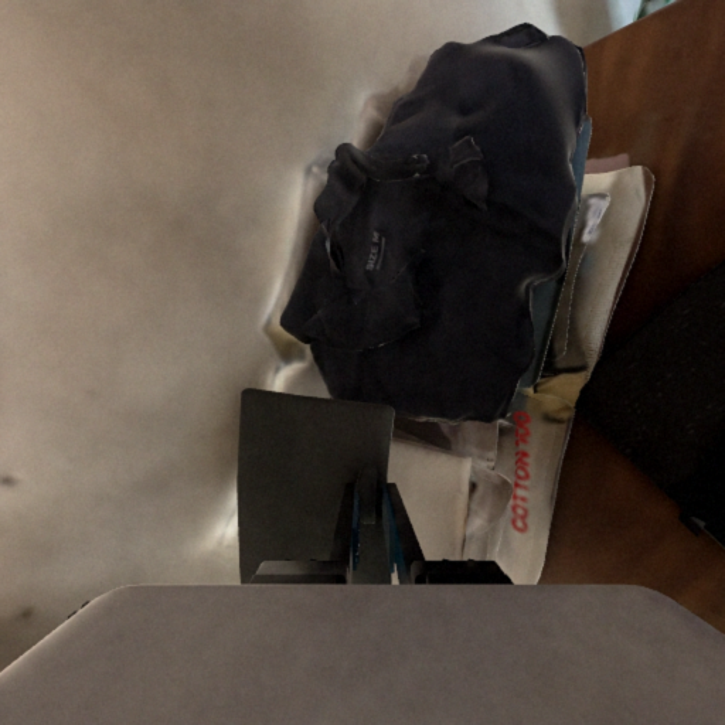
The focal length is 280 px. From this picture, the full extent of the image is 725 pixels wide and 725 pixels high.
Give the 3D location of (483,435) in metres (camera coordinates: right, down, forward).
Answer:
(0.121, 0.073, 0.280)

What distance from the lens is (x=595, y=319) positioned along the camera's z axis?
0.892 ft

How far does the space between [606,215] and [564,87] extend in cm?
12.2

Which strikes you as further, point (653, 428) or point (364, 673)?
point (653, 428)

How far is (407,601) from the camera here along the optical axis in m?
0.07

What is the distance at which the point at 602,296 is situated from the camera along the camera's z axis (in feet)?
0.88

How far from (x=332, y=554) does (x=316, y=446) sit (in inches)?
3.66

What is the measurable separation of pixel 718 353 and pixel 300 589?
33.9cm

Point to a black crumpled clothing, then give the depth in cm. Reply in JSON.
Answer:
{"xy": [451, 282], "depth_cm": 20.7}

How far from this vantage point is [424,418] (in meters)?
0.24

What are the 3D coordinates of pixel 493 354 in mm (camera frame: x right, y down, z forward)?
(96, -6, 205)

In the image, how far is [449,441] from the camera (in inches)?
11.76

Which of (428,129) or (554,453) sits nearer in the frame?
(428,129)

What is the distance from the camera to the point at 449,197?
0.19 meters

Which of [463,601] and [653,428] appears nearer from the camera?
[463,601]

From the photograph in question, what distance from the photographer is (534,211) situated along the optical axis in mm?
181

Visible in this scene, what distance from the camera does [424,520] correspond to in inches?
10.04

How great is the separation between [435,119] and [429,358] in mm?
169
